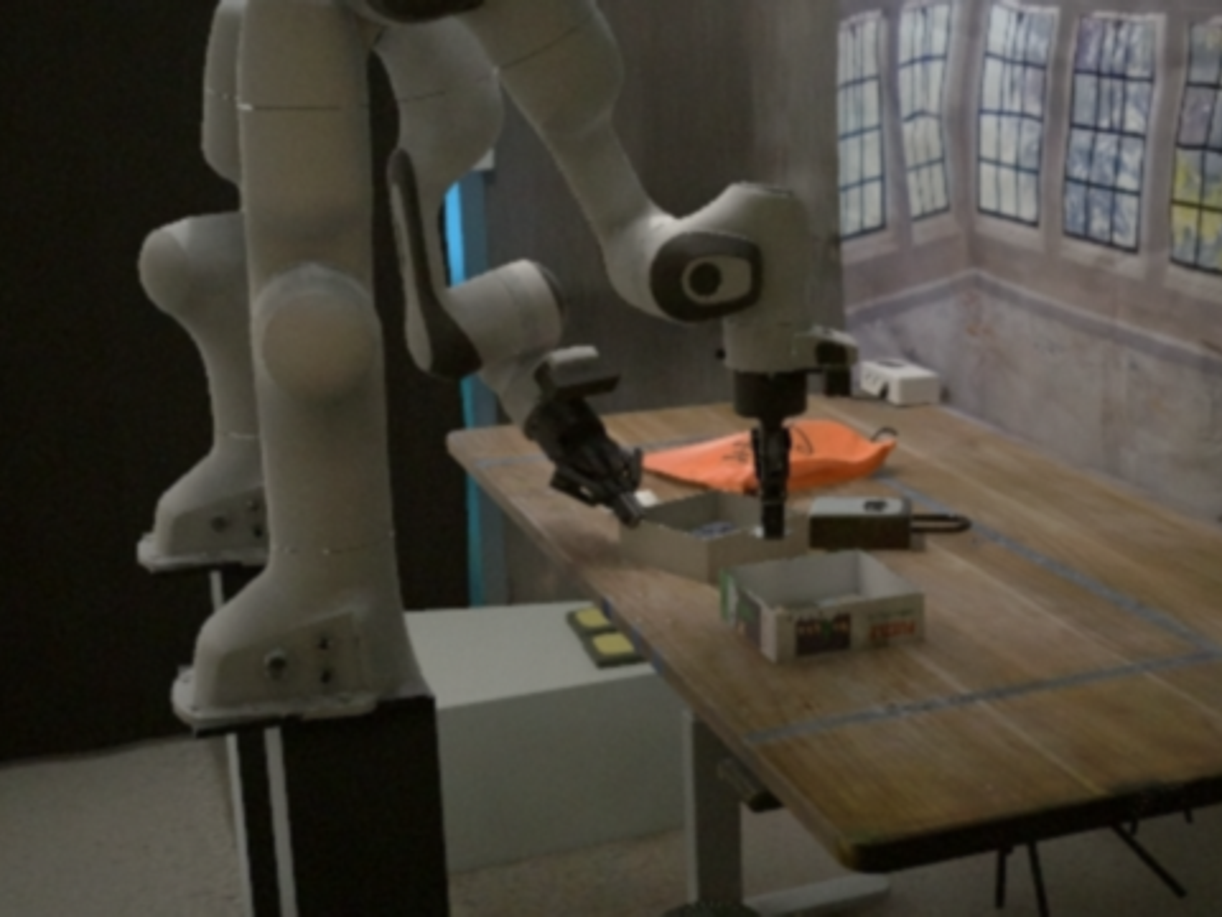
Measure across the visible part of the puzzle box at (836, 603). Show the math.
Real size ≈ 20.5 cm
Edges: (725, 619), (923, 592)
Size in pixels = √((923 − 725)² + (619 − 592)²) = 200 px
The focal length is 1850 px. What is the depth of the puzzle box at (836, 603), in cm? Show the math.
Depth = focal length × real size ÷ size in pixels = 1850 × 20.5 ÷ 200 = 189.6 cm
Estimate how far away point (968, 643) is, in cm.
178.1
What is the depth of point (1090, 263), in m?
2.325
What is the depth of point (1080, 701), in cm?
162.8
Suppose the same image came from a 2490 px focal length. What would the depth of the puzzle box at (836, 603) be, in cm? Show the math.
Depth = focal length × real size ÷ size in pixels = 2490 × 20.5 ÷ 200 = 255.2 cm
